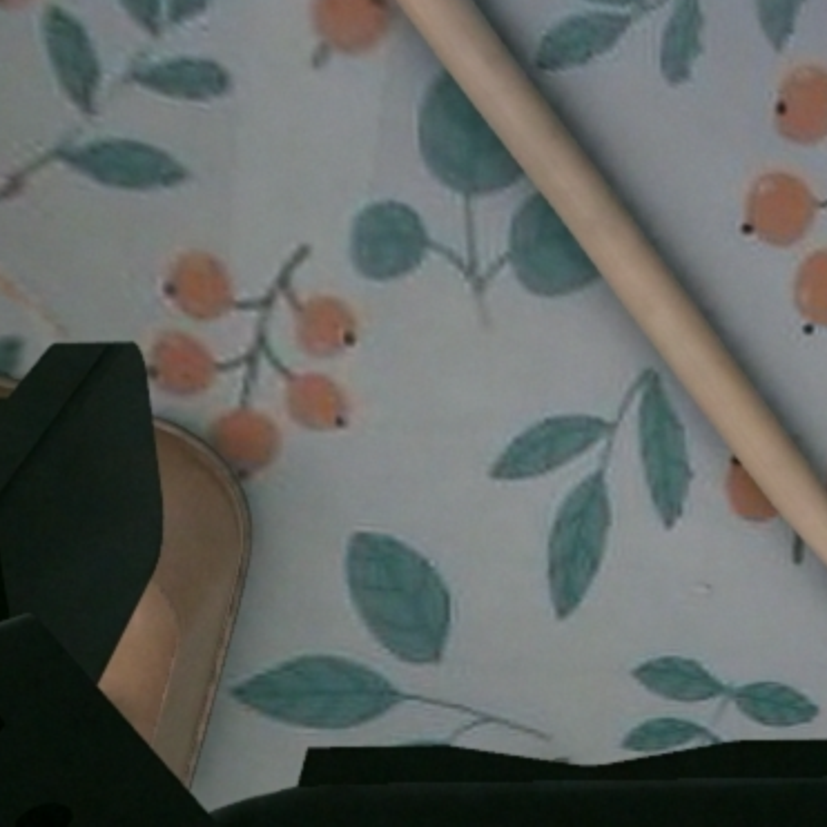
the point at (45,181) left-right relation to gripper ... Left
gripper lateral delta to the point at (747,119) ... 3.9 cm right
the point at (45,181) depth along approach from fingertips ... 29.7 cm
